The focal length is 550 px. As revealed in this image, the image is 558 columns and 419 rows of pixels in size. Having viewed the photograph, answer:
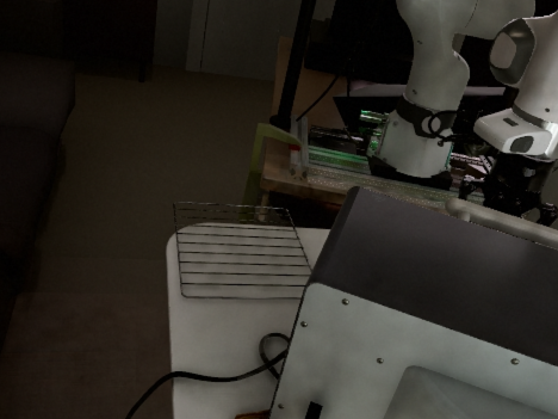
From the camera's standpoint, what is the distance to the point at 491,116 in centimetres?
72.8

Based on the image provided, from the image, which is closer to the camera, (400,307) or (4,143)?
(400,307)

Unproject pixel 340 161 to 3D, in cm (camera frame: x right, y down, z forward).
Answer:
(13.2, -10.2, 118.0)

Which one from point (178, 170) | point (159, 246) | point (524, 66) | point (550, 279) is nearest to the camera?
point (550, 279)

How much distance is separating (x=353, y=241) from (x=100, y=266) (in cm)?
154.4

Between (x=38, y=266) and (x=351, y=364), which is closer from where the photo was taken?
(x=351, y=364)

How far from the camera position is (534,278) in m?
0.53

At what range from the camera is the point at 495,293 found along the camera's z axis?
496mm

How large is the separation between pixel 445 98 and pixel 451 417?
0.73m

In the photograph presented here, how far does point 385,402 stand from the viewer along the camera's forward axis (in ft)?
1.62

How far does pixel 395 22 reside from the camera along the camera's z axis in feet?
5.93

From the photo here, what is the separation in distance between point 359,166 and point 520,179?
0.48 meters

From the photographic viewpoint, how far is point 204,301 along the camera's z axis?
2.363 feet

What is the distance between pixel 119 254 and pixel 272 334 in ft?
4.63

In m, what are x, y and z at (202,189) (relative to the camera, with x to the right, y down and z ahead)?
(-0.347, -0.092, 2.495)

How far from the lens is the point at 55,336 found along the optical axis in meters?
1.60

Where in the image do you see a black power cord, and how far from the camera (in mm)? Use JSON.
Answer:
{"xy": [261, 351], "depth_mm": 649}

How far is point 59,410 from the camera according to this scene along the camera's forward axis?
1.39 meters
